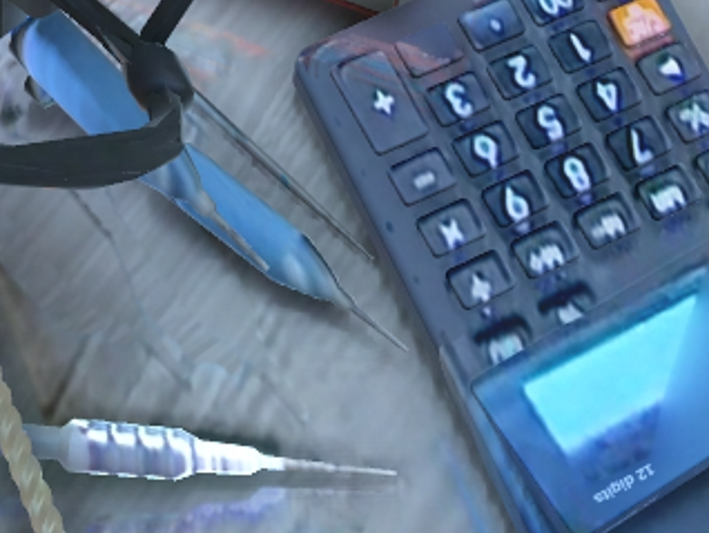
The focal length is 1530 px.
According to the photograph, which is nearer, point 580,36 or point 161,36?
point 161,36

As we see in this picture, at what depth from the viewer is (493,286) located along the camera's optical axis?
14.83 inches

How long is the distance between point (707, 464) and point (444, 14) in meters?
0.133

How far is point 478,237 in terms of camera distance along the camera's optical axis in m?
0.380

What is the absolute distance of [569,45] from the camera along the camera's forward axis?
39.7cm

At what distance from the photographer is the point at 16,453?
0.349 meters

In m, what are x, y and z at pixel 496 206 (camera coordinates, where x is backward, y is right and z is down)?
(-0.382, 0.036, -0.015)

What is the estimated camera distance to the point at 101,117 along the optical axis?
0.320 metres

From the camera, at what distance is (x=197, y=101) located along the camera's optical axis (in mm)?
393

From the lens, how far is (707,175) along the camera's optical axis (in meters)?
0.392

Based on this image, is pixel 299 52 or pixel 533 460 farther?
pixel 299 52

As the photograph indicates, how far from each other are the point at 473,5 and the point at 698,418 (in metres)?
0.122

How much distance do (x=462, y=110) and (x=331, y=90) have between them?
34 millimetres

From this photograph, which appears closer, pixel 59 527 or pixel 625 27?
pixel 59 527

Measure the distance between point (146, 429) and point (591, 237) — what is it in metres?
0.119

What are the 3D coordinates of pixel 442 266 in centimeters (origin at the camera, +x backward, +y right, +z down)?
(-37.9, 2.2, 0.0)

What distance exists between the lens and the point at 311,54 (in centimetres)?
39.0

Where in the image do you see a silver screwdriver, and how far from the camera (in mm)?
[157,453], 358 mm
